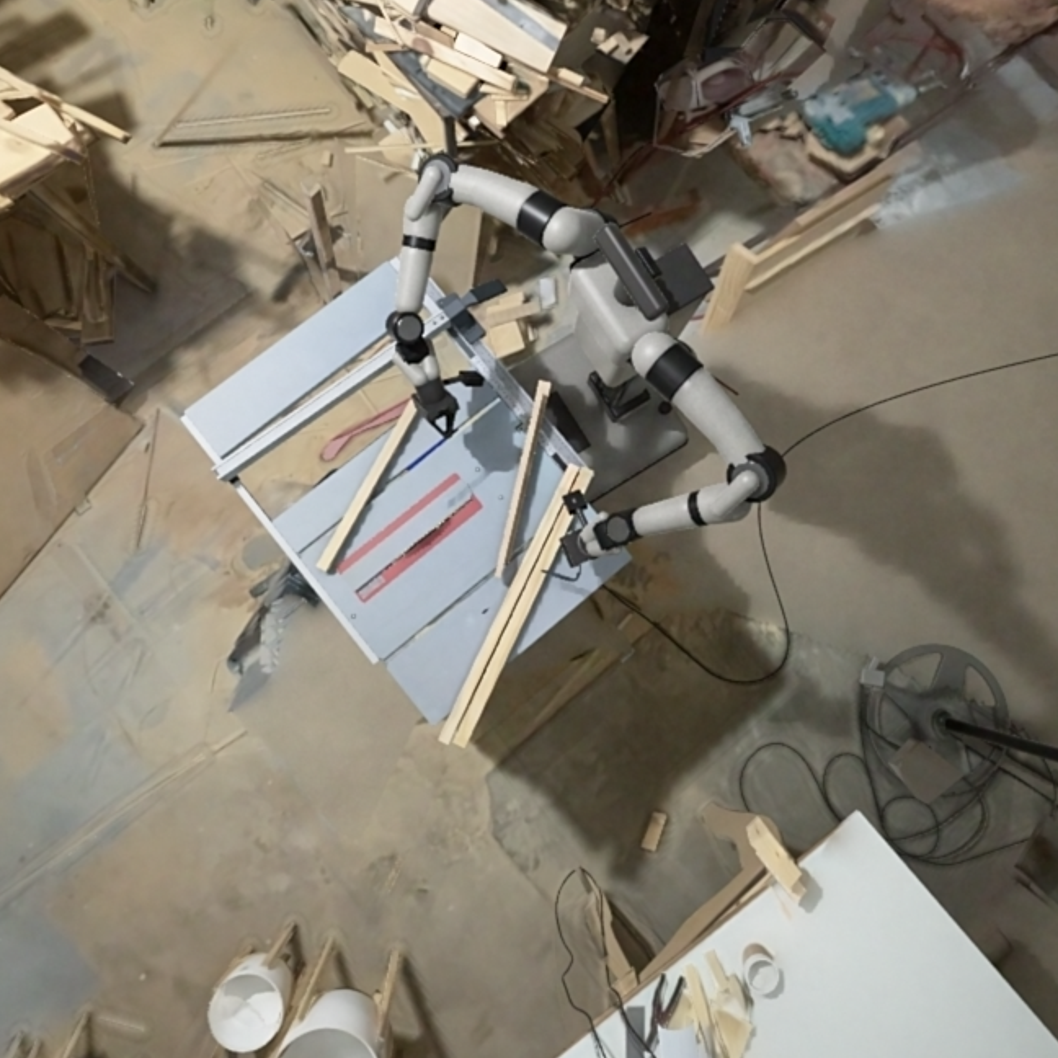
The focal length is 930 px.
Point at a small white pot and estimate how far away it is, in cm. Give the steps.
Position in the image: (252, 1003)
Edge pixels: (228, 969), (292, 1001)
Apparent size = √((292 - 228)² + (1001 - 969)²) = 72 px
Actual size ≈ 18.7 cm
Depth = focal length · actual size / apparent size = 930 · 18.7 / 72 = 241.5 cm
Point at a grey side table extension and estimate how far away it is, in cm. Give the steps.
Position in the image: (330, 350)
Edge pixels: (285, 336), (322, 385)
Apparent size = √((322 - 285)² + (385 - 336)²) = 61 px
Actual size ≈ 13.8 cm
Depth = focal length · actual size / apparent size = 930 · 13.8 / 61 = 210.4 cm
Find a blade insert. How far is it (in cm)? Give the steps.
Position in the image: (451, 492)
Edge pixels: (349, 586), (471, 488)
Apparent size = √((471 - 349)² + (586 - 488)²) = 156 px
Actual size ≈ 33.7 cm
Depth = focal length · actual size / apparent size = 930 · 33.7 / 156 = 200.9 cm
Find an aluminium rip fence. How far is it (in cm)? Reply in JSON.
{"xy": [255, 448], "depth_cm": 200.2}
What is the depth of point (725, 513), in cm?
158.2
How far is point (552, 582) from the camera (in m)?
2.043
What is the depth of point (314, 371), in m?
2.084
